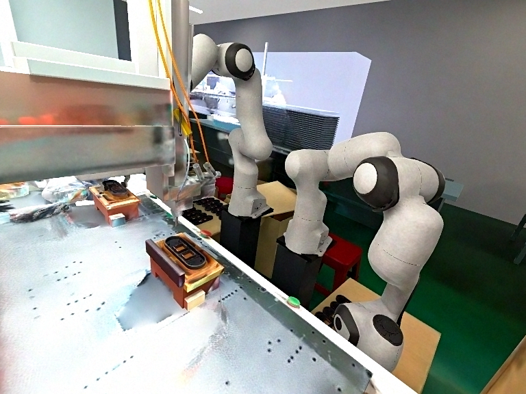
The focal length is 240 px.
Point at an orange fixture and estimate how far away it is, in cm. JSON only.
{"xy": [194, 283], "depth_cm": 50.0}
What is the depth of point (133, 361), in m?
0.414
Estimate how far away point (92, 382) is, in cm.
38.0
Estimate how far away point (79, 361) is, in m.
0.404
